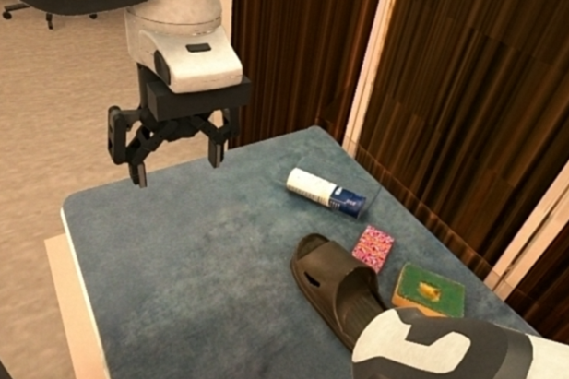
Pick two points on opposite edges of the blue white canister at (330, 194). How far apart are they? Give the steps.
Physical span ~ 17.8 cm
Edge pixels: (288, 177), (362, 208)
Span in the image = sqrt((362 - 288)**2 + (208 - 177)**2) = 80 px
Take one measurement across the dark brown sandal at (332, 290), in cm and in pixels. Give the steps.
Physical span ~ 12.1 cm
Edge pixels: (312, 307), (366, 264)
Span in the image = sqrt((366 - 312)**2 + (307 - 264)**2) = 69 px
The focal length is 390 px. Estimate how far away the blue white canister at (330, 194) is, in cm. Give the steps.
Distance from the camera = focal length * physical span / span in the image = 390 * 17.8 / 80 = 86.8 cm
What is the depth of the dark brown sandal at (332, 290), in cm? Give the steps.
Distance from the camera = focal length * physical span / span in the image = 390 * 12.1 / 69 = 68.4 cm
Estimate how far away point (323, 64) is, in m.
1.18
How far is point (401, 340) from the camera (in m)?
0.32
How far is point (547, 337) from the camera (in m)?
0.89
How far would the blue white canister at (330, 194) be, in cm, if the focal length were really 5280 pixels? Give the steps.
Distance from the camera = focal length * physical span / span in the image = 5280 * 17.8 / 80 = 1174.8 cm
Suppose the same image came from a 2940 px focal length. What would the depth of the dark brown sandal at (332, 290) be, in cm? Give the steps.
Distance from the camera = focal length * physical span / span in the image = 2940 * 12.1 / 69 = 515.6 cm
